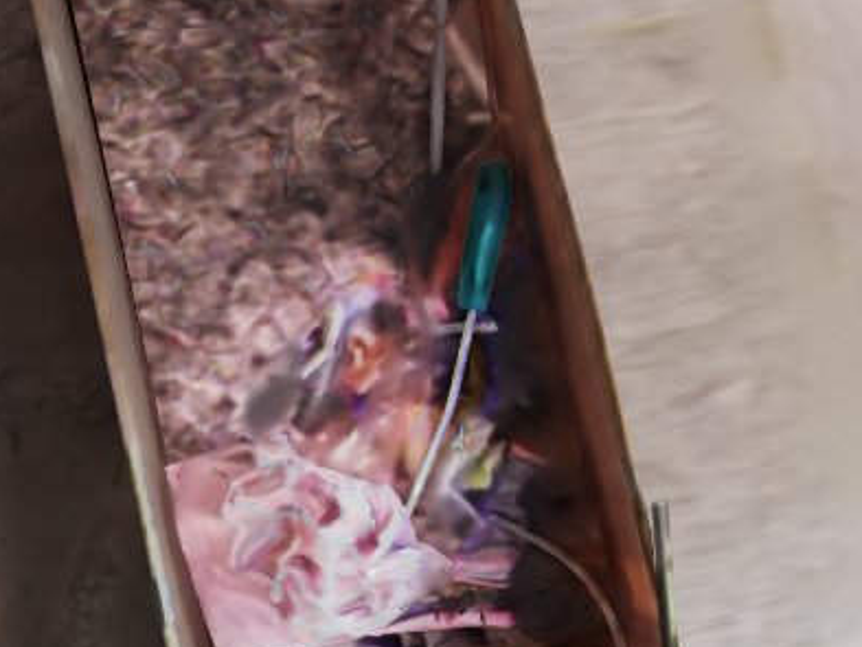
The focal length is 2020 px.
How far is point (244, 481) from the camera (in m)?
1.180
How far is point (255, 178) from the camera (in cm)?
129.3
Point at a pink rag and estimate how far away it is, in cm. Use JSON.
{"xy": [270, 593], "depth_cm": 118.5}
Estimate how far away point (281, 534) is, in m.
1.189
